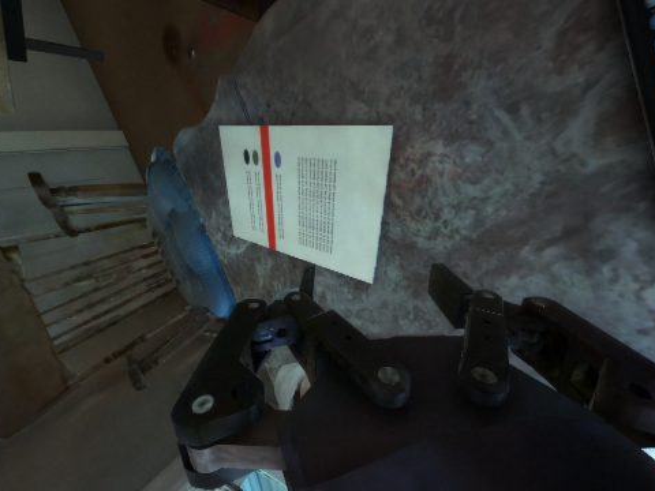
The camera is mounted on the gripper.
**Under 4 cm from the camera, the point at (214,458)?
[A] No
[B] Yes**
[A] No

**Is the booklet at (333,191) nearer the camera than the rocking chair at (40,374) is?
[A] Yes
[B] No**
[A] Yes

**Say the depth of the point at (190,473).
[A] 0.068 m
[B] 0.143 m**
[A] 0.068 m

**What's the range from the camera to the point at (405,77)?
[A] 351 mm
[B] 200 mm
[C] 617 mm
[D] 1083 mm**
[B] 200 mm

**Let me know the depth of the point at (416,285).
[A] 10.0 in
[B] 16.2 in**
[A] 10.0 in

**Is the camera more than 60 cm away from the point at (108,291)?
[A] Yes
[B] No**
[A] Yes

